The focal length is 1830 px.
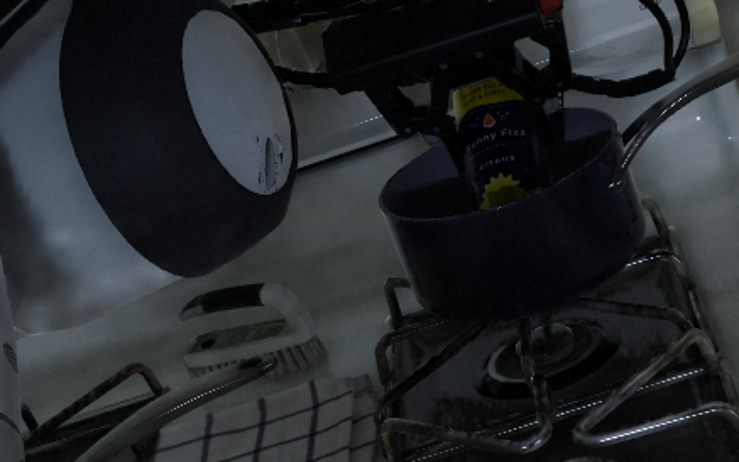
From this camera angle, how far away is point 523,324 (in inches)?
45.99

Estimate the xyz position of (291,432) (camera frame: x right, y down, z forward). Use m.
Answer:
(-0.052, 0.134, 1.221)

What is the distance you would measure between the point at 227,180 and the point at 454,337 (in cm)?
71.9

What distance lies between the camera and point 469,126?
1225 millimetres

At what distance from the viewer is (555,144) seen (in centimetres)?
123.1

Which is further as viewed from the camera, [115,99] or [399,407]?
[399,407]

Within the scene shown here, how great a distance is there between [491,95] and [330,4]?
1.731 feet

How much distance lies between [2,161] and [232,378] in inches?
17.40

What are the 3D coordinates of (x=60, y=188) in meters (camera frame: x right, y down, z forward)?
(-0.103, -0.014, 0.614)

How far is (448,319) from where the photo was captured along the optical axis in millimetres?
1192

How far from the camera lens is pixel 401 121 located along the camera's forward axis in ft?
3.982

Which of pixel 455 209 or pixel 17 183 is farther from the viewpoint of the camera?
pixel 455 209

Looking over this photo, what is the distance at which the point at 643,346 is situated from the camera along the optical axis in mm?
1202

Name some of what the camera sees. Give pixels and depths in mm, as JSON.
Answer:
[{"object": "dark blue saucepan", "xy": [489, 249], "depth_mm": 1144}]

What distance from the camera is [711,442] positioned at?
1.054 metres

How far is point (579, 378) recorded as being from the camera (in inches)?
46.88

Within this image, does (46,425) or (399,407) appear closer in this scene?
(399,407)

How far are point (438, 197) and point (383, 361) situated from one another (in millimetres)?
127
